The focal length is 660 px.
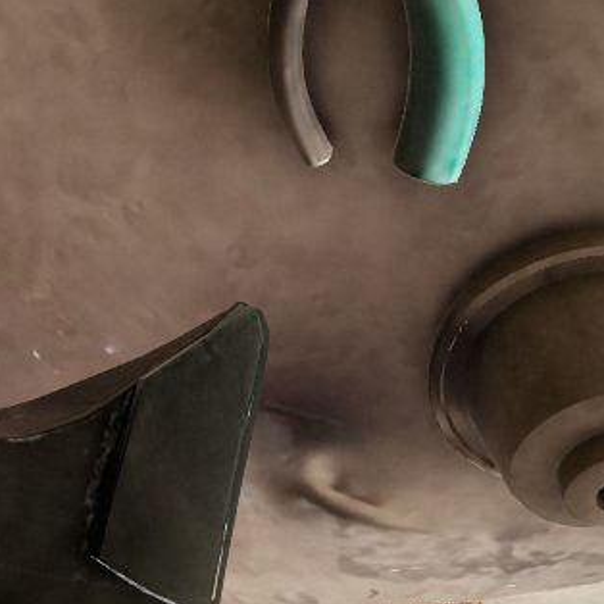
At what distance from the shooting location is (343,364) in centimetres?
22.8

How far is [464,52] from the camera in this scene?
0.475 ft

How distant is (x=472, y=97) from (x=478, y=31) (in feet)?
0.05

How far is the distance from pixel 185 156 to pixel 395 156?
0.211 feet

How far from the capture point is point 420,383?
22.7 centimetres

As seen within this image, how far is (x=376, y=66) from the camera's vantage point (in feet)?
0.54

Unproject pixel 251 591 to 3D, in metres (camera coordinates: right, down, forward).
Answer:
(-0.033, 0.156, 0.339)

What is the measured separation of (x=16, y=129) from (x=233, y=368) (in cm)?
12.4

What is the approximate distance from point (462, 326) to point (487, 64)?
0.08m

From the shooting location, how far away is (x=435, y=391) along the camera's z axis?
0.21 meters

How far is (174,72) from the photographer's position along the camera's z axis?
0.582 feet

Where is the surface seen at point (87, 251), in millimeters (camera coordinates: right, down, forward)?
(-74, -16, 221)

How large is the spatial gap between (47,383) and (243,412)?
0.16 meters

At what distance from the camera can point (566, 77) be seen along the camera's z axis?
15.5 centimetres

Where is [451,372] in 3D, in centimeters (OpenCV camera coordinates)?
(4.8, 2.3, 21.2)

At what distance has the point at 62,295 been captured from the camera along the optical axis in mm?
236

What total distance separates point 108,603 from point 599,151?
159 mm

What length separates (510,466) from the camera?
181mm
